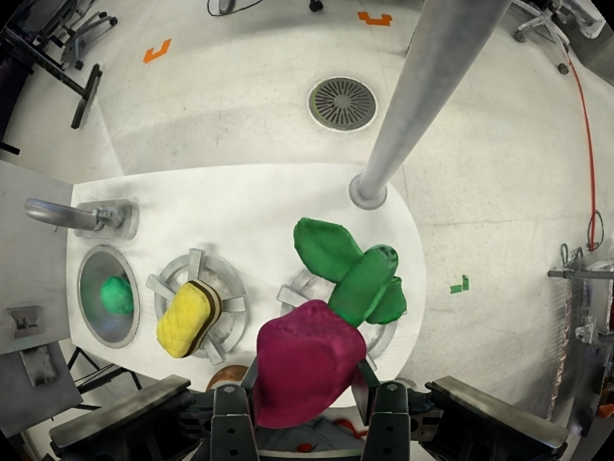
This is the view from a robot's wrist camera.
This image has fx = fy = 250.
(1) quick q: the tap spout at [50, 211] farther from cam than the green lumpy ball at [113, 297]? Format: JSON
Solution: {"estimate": false}
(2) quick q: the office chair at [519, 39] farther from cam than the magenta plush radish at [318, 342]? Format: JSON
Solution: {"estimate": true}
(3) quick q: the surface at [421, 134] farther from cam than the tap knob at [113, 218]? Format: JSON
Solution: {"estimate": false}
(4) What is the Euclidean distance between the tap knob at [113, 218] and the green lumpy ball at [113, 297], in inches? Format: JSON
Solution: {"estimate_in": 5.2}
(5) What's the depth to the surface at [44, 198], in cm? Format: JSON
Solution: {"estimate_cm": 25.7}
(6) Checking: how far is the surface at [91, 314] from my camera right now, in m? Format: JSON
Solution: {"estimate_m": 0.305}
